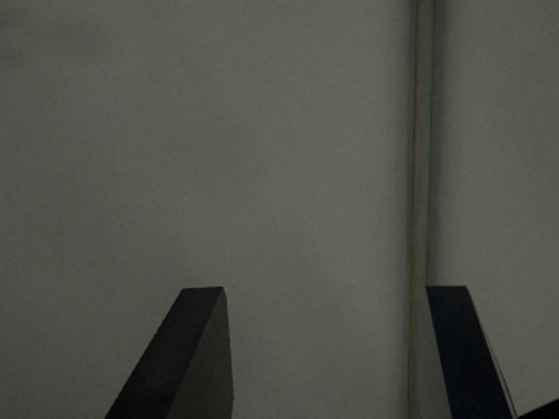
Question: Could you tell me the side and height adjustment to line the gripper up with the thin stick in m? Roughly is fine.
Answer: right: 0.02 metres and up: 0.01 metres

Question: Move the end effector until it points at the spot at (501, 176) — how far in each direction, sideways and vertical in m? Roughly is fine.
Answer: right: 0.04 metres and up: 0.00 metres

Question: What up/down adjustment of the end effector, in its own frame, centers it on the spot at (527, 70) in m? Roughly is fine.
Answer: up: 0.03 metres

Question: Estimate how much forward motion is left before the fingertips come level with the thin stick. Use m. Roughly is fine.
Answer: 0.07 metres

